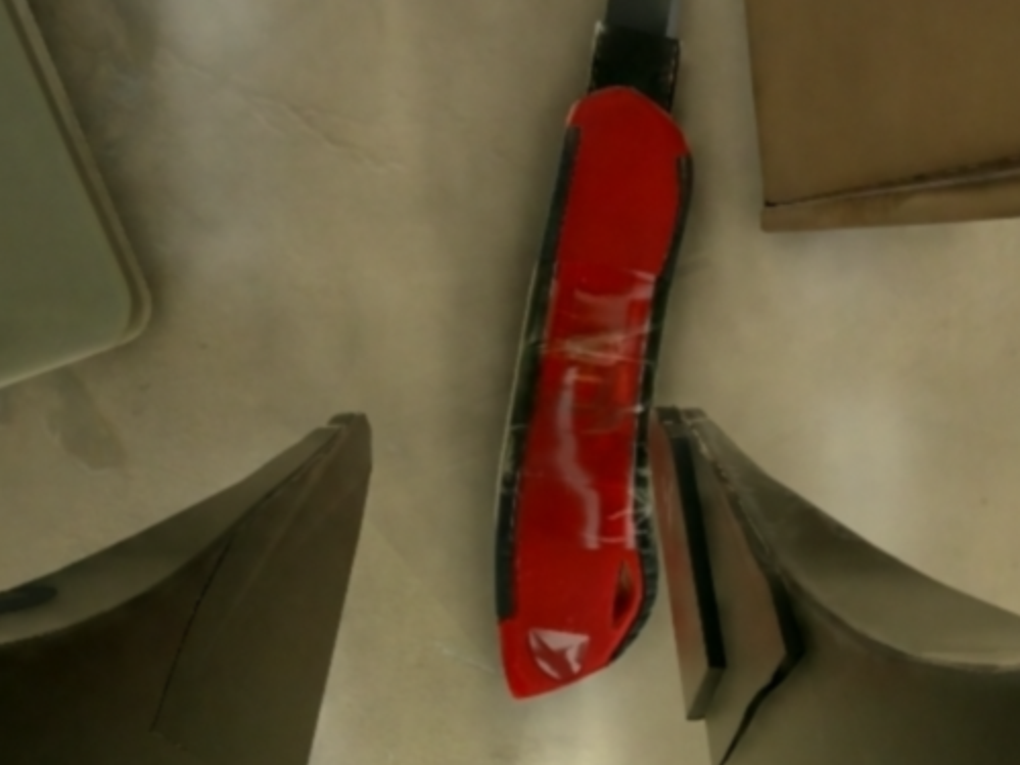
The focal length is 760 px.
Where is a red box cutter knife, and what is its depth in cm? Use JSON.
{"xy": [563, 455], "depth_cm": 17.7}
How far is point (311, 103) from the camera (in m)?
0.184
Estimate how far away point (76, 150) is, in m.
0.173
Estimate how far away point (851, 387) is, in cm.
19.7
